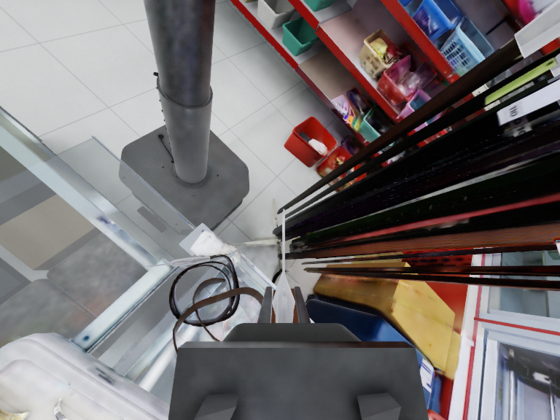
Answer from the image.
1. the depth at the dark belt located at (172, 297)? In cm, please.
41.8 cm
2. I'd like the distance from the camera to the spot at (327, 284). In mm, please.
1456 mm
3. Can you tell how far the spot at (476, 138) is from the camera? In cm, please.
28.4 cm
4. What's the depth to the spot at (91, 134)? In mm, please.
1273 mm
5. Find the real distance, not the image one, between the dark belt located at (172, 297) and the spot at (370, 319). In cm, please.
91.9 cm
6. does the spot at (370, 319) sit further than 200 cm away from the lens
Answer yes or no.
No
